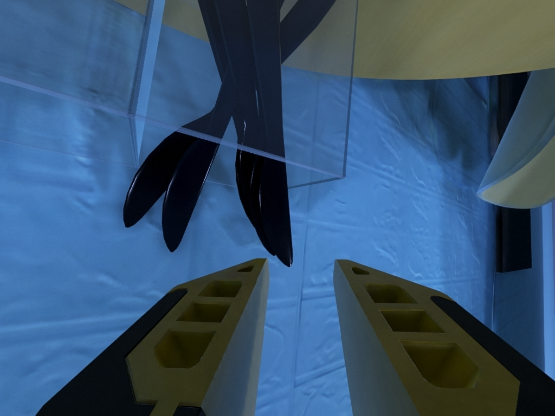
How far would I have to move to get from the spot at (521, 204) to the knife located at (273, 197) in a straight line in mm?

548

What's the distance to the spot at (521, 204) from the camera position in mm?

423

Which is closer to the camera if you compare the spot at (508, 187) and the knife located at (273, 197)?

knife located at (273, 197)

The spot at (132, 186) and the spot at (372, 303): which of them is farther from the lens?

spot at (132, 186)

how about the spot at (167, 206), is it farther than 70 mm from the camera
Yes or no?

yes

